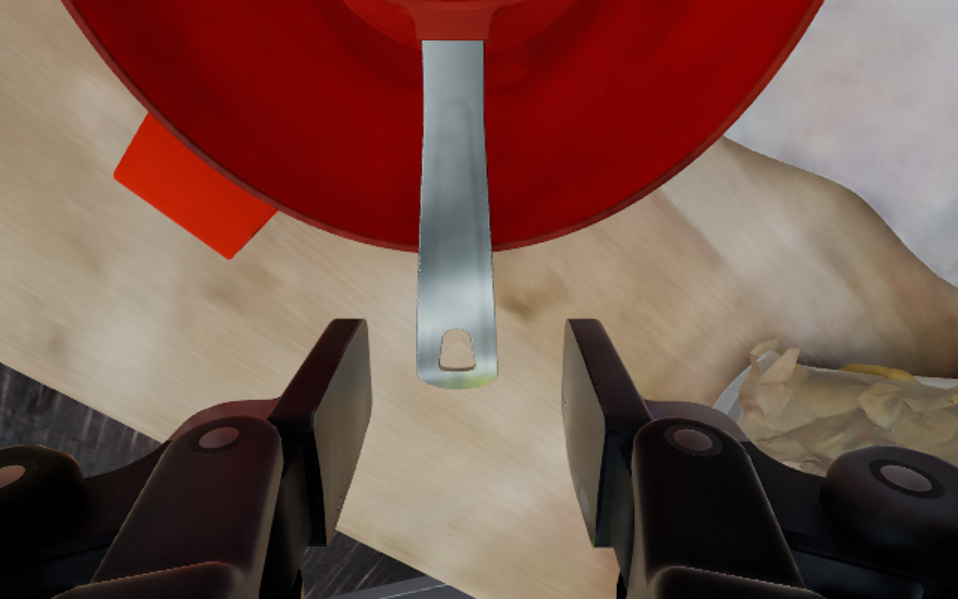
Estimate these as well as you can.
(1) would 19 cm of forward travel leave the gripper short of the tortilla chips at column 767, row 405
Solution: No.
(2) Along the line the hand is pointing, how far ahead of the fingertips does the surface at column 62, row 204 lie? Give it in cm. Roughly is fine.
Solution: 10 cm.
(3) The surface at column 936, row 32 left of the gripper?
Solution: No.
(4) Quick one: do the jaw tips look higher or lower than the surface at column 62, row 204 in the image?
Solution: Lower.
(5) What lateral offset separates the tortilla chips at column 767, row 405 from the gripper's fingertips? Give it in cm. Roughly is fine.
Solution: Right 12 cm.
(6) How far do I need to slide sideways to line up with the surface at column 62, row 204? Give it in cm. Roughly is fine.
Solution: Left 16 cm.
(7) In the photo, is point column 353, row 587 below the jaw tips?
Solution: Yes.
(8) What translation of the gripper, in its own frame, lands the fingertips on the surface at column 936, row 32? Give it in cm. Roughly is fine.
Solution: Right 15 cm; up 7 cm; forward 8 cm.
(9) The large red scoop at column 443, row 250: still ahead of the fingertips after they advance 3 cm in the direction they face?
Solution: No.
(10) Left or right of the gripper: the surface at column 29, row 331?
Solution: Left.
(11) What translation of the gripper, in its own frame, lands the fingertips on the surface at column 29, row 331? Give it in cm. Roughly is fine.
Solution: Left 20 cm; down 4 cm; forward 11 cm.
